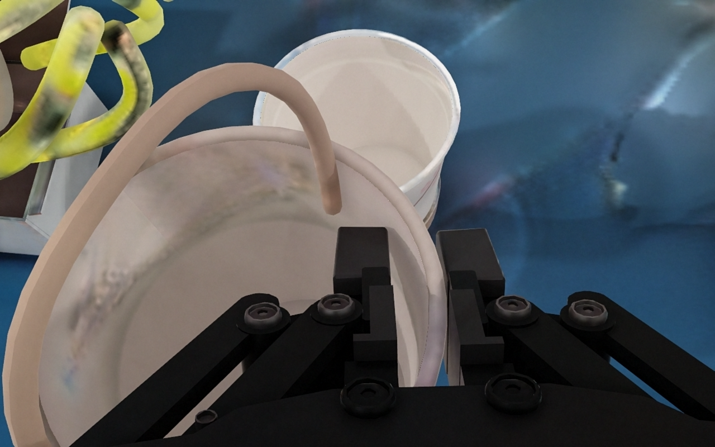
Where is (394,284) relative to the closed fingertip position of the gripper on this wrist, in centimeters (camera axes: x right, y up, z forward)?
(-0.3, -0.6, 0.9)

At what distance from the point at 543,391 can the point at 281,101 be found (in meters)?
0.217

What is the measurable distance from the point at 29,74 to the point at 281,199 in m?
0.235

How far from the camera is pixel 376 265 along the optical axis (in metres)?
0.119

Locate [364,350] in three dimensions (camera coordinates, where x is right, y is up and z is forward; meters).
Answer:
(0.001, -0.016, 0.102)

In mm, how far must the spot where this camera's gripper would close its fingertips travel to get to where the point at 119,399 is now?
59

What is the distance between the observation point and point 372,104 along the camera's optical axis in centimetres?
31.6

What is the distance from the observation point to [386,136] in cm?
33.4

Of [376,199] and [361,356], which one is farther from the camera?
[376,199]

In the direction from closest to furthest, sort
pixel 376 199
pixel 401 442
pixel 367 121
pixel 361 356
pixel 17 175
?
1. pixel 401 442
2. pixel 361 356
3. pixel 376 199
4. pixel 367 121
5. pixel 17 175

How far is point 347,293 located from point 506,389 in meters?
0.037

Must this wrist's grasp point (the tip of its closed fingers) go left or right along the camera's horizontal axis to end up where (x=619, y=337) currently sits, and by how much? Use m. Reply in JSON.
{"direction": "right", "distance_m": 0.024}

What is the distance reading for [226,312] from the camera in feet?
0.357

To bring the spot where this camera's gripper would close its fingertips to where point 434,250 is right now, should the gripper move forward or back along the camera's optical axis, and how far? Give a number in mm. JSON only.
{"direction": "back", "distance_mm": 21}

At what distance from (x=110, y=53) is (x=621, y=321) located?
9.10 inches

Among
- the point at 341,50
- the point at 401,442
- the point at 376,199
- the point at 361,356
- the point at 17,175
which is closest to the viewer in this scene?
the point at 401,442

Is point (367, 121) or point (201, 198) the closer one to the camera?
point (201, 198)

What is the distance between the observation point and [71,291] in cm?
13.3

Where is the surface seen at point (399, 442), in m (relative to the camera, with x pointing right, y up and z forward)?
(0.004, -0.022, 0.080)

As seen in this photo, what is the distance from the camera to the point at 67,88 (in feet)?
0.902

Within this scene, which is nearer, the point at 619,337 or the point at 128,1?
the point at 619,337

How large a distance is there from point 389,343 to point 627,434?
32mm

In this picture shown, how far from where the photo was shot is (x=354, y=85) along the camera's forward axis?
306 mm

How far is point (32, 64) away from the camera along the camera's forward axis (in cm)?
30.0

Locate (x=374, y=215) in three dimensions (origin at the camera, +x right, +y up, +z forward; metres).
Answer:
(0.003, 0.001, 0.136)

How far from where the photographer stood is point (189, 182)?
5.53 inches
